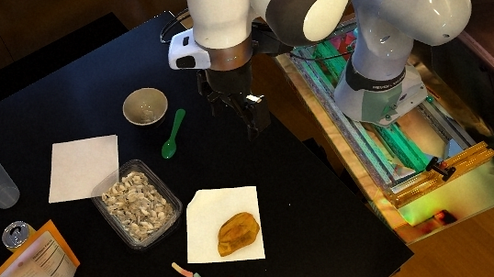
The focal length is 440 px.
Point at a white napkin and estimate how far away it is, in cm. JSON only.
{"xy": [82, 173], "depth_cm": 108.6}
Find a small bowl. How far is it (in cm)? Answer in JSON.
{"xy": [130, 107], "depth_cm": 114.3}
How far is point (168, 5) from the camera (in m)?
2.219
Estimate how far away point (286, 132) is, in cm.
110.2
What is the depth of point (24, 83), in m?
1.660
